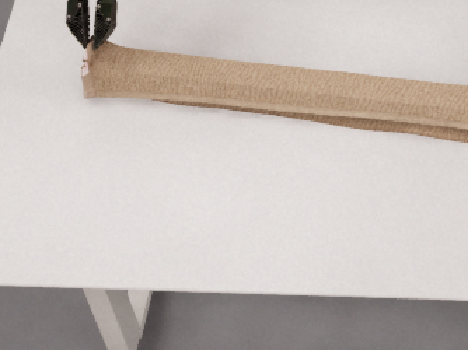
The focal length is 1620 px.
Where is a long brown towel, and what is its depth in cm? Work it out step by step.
Pixel: (365, 107)
Endpoints: (338, 125), (345, 71)
Size in pixels = sqrt((345 - 338)^2 + (125 - 71)^2) = 54 px
Physical size ≈ 8.2 cm
Depth = focal length * physical size / size in pixels = 1620 * 8.2 / 54 = 246.0 cm
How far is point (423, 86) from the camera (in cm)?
240.3
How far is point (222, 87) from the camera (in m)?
2.425
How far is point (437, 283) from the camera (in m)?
2.232
